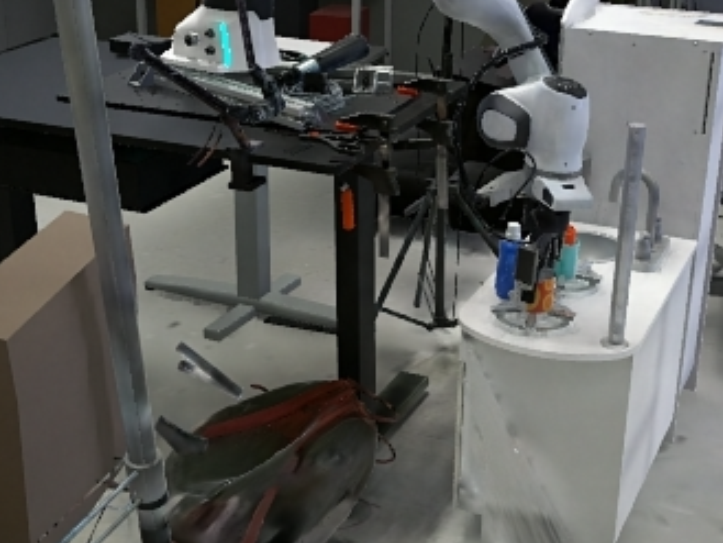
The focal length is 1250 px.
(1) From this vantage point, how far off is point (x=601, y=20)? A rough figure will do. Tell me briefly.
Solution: Point (x=601, y=20) sits about 2.4 meters away.
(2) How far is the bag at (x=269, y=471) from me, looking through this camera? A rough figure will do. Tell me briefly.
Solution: 2.1 meters, roughly.
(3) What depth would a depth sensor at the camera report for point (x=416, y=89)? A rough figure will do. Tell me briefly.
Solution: Depth: 2.3 meters.
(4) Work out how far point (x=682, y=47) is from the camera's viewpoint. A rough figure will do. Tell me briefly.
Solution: Its depth is about 2.3 meters.
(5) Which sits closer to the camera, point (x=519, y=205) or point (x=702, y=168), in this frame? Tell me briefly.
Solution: Point (x=702, y=168) is nearer the lens.
